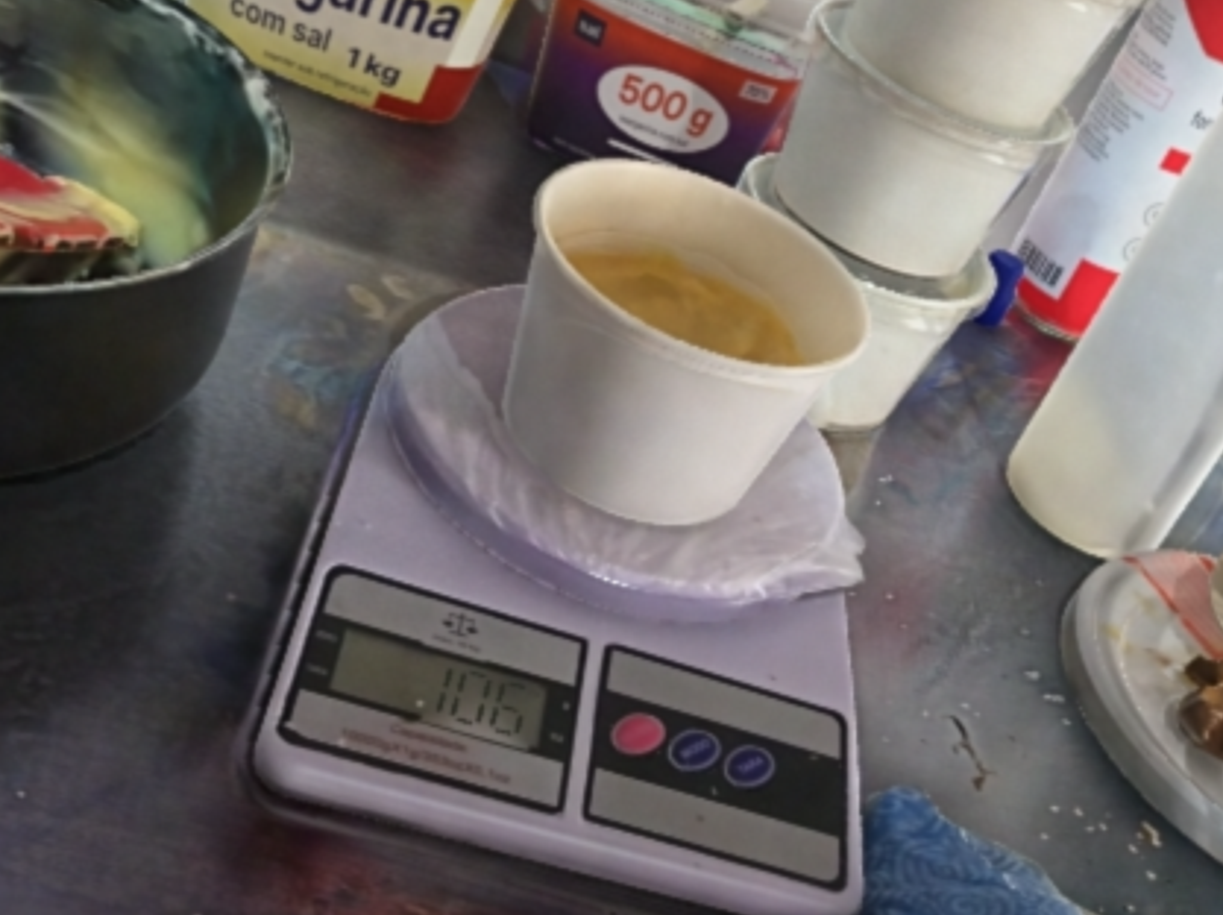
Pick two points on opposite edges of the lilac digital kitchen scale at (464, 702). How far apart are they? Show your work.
Physical size ≈ 15.1 cm
Edge pixels: (331, 522), (850, 656)
Size in pixels = sqrt((850 - 331)^2 + (656 - 522)^2) = 536 px
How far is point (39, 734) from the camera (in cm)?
38.7
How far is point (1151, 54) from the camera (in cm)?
73.8
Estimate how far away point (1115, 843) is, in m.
0.508
